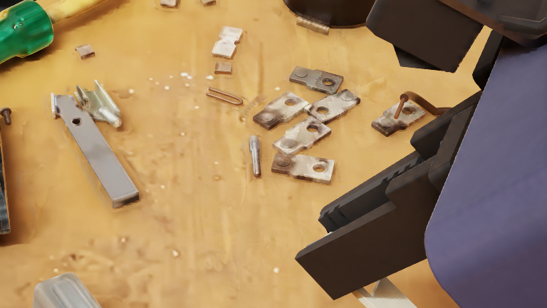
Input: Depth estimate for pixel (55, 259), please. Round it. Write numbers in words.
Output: Sixteen inches
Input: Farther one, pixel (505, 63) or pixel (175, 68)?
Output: Pixel (175, 68)
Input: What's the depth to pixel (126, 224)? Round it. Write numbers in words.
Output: Sixteen inches
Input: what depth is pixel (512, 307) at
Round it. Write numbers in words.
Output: Seven inches
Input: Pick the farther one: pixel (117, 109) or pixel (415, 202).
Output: Pixel (117, 109)
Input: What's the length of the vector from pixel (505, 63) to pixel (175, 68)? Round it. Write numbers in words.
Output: Eleven inches
